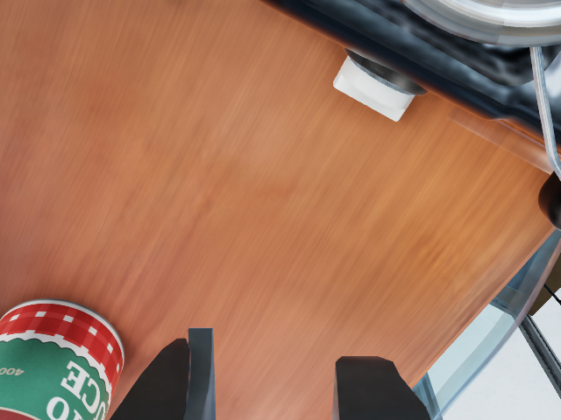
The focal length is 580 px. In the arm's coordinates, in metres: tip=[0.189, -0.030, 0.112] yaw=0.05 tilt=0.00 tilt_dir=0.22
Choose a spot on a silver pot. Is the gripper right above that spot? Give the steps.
Silver pot: at (549, 136)
Where the gripper would land: (275, 167)
Error right in the image ≈ 0.072 m
Error up in the image ≈ 0.041 m
Image right, in the arm's axes = (cos(yaw), sin(yaw)) = (cos(0.05), sin(0.05)) = (0.999, 0.050)
Image up, in the arm's axes = (-sin(yaw), cos(yaw)) = (-0.050, 0.999)
Move = error right × image right + error up × image up = 0.072 × (0.999, 0.050) + 0.041 × (-0.050, 0.999) = (0.070, 0.045) m
Target = tip + move = (0.189, -0.030) + (0.070, 0.045) = (0.259, 0.015) m
Distance to move = √(0.070² + 0.045²) = 0.083 m
Lined up (within 0.02 m)? 0.083 ≥ 0.02, so no
